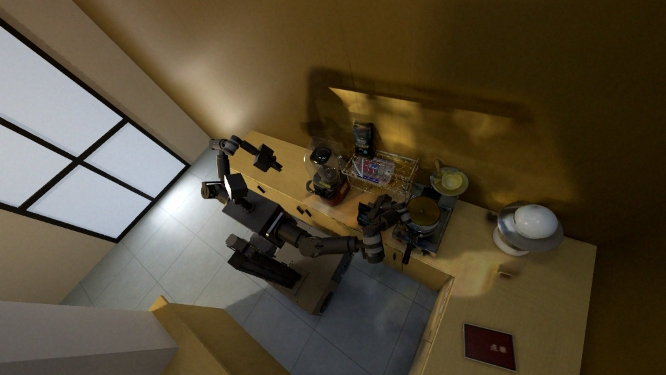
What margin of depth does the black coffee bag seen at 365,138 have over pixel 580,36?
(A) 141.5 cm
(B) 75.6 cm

B

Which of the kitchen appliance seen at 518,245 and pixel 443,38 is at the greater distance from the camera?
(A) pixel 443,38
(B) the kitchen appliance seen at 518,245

B

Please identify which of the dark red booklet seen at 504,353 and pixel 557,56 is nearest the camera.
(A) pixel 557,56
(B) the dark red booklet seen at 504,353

A

